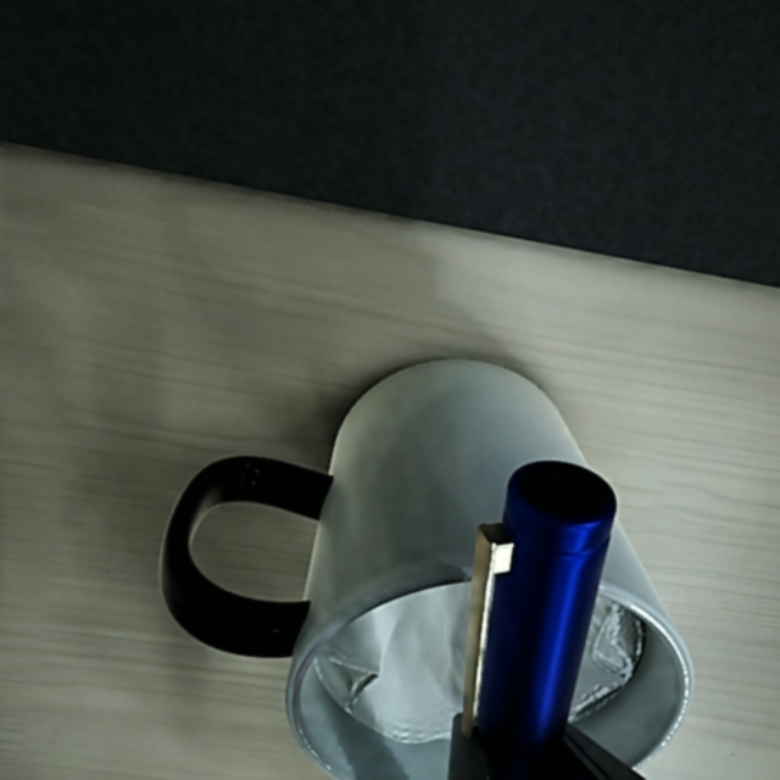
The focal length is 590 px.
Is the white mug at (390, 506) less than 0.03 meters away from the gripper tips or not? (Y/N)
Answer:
N
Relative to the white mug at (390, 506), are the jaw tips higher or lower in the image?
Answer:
lower
